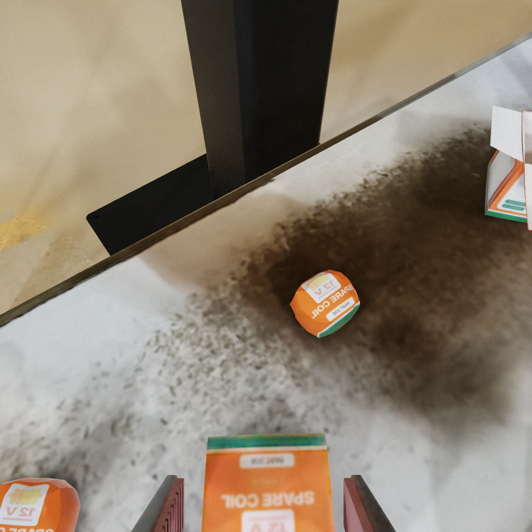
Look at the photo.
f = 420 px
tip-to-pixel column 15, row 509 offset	left 10 cm, down 1 cm, forward 1 cm
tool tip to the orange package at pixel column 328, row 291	10 cm
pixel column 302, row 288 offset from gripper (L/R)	right 2 cm
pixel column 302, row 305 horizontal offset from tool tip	right 2 cm
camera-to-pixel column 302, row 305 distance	23 cm
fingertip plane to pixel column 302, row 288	6 cm
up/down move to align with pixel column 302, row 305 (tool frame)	up 7 cm
